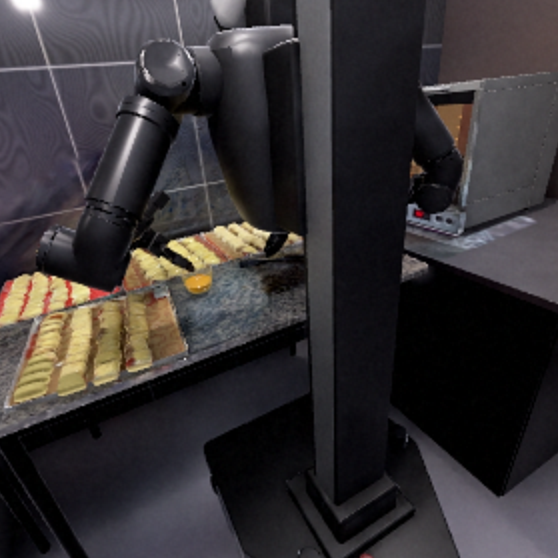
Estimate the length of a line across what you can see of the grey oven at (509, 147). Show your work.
Physical span: about 59.9 cm
Endpoints: (457, 233), (556, 72)
Span in the image = sqrt((556 - 457)^2 + (233 - 72)^2) = 189 px
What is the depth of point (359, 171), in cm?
47.2
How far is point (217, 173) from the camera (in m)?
1.43
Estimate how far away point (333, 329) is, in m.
0.57
